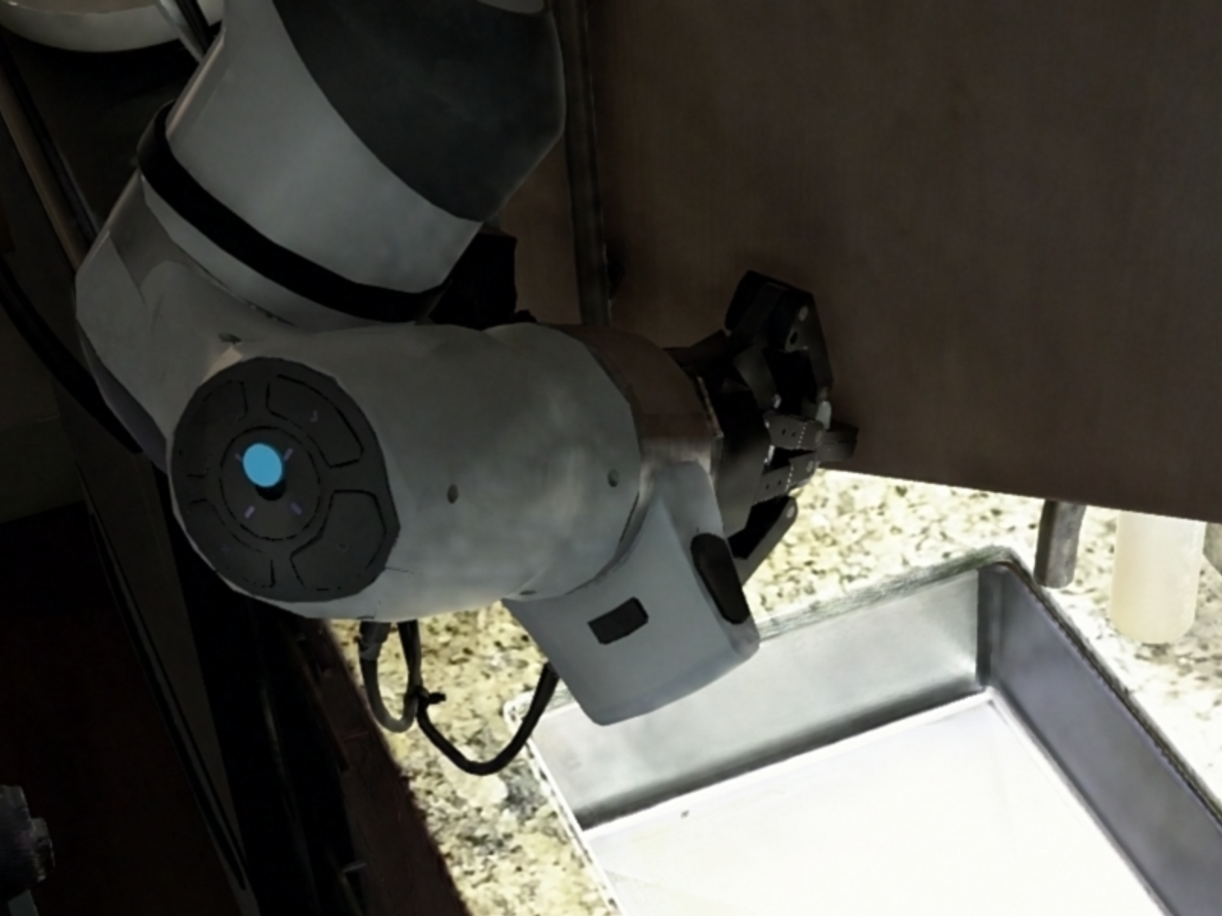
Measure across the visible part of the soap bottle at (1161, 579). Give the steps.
Physical size ≈ 5.9 cm
Edges: (1112, 574), (1197, 584)
Size in the image = √((1197 - 1112)² + (584 - 574)²) = 86 px
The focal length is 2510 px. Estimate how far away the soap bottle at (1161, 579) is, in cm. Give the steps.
Distance from the camera = focal length · physical size / size in the image = 2510 · 5.9 / 86 = 172.2 cm
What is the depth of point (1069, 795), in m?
1.88
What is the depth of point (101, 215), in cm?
213.5
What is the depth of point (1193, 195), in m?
0.89
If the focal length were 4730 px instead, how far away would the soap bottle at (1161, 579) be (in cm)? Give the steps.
Distance from the camera = focal length · physical size / size in the image = 4730 · 5.9 / 86 = 324.5 cm
